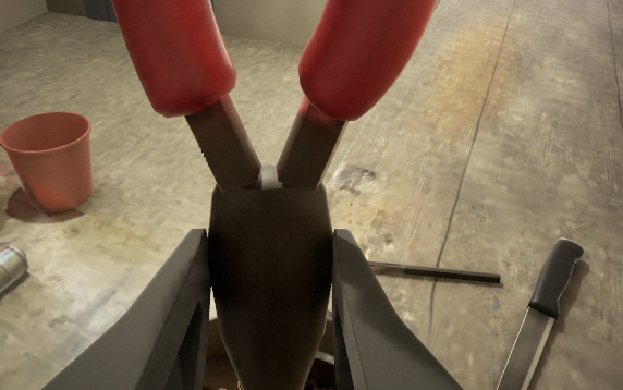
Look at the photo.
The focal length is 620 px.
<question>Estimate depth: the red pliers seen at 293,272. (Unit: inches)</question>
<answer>The red pliers seen at 293,272 sits 5.0 in from the camera.</answer>
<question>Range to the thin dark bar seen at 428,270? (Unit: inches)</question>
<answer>The depth of the thin dark bar seen at 428,270 is 19.3 in.</answer>
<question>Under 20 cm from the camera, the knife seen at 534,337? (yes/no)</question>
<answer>No.</answer>
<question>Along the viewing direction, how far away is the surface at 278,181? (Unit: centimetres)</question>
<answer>The distance between the lens and the surface at 278,181 is 12.1 cm.</answer>
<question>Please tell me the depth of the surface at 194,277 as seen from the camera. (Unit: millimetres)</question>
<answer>The surface at 194,277 sits 113 mm from the camera.</answer>
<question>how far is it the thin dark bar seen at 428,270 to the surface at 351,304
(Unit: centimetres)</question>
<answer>The actual distance between the thin dark bar seen at 428,270 and the surface at 351,304 is close to 40.3 cm.</answer>
